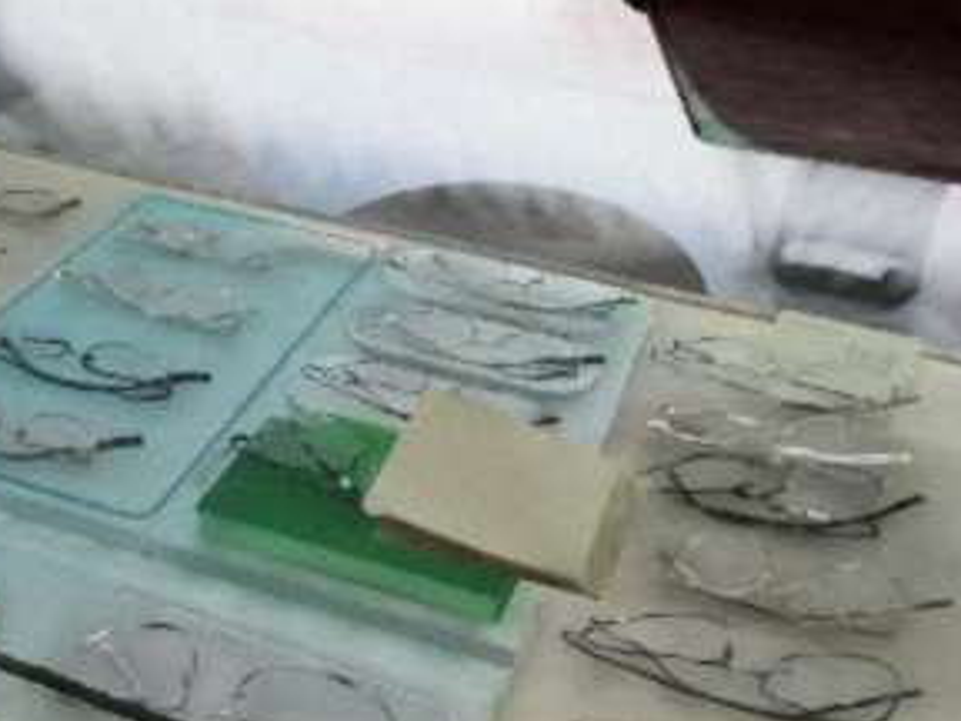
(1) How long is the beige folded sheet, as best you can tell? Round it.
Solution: 0.06m
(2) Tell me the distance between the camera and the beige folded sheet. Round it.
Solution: 0.24m
